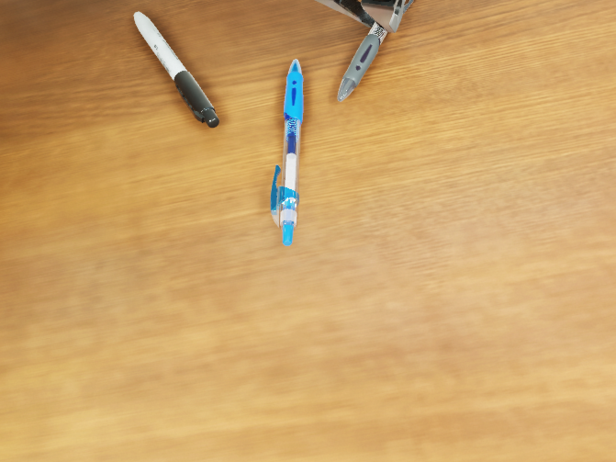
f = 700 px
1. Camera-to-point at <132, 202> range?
About 43.4 centimeters
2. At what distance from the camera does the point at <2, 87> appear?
About 51.6 centimeters
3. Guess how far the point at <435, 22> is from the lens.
About 47.8 centimeters
